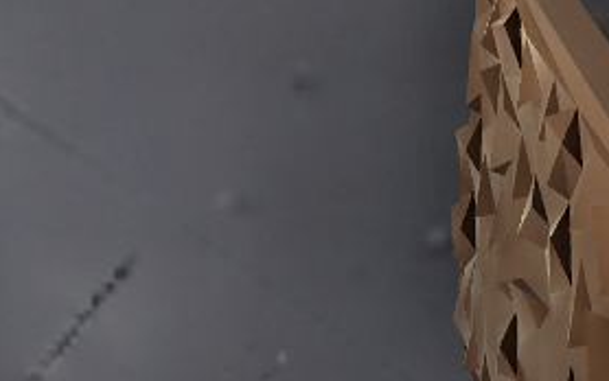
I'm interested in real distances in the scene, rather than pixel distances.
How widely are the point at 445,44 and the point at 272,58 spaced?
1.2 centimetres

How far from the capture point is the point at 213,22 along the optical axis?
0.336 ft

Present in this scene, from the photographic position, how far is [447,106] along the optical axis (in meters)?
0.105

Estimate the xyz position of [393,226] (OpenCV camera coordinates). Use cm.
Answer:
(0.6, 0.3, 10.9)

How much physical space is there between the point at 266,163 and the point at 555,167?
0.047m

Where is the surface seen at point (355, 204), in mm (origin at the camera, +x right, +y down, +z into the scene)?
(4, 1, 109)

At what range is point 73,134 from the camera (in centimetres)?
10.6

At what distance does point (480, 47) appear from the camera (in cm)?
8.1

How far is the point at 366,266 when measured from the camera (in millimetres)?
111

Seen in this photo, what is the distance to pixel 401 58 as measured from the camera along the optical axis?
104 mm

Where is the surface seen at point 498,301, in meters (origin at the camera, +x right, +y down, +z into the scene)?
(0.010, 0.006, 0.077)

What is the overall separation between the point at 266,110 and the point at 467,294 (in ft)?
0.082

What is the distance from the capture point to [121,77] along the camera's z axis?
0.342 ft

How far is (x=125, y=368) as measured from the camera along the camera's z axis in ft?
0.376

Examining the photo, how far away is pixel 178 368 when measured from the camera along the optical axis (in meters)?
0.115
